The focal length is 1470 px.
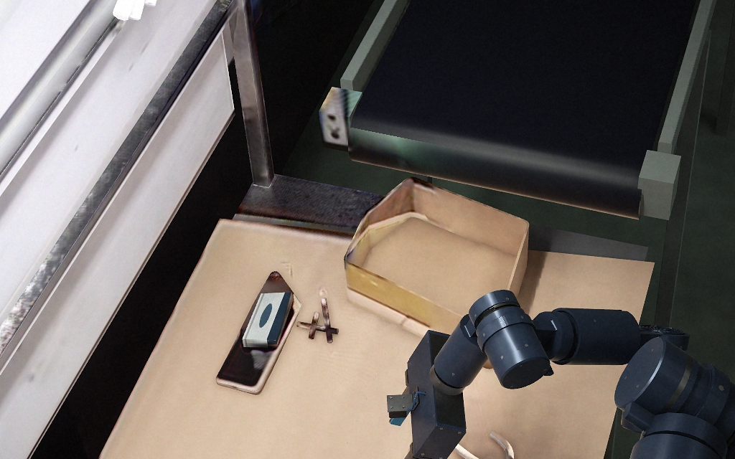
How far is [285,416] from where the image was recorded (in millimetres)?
2234

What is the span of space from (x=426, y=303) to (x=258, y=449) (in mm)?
339

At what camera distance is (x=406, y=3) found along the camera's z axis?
246.1 cm

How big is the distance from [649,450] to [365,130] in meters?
0.842

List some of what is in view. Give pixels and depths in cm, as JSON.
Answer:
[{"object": "dark flat slab", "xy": [246, 363], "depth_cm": 229.7}, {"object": "small rectangular box", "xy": [265, 326], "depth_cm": 232.2}]

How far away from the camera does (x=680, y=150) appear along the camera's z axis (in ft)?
8.385

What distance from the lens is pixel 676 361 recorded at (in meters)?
1.612

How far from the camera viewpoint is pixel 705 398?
1608mm

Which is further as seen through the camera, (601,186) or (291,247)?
(291,247)

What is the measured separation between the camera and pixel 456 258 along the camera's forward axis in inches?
95.72

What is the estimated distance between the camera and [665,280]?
2.796 metres

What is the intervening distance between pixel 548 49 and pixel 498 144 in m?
0.232

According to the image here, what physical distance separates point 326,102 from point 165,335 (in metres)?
0.458

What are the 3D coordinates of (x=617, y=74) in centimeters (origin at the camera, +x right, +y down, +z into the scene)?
(38.8, -24.1, 228.3)

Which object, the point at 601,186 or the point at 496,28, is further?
the point at 496,28

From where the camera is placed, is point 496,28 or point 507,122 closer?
point 507,122

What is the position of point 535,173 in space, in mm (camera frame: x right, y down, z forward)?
(249, -83, 2177)

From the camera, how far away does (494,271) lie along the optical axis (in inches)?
94.80
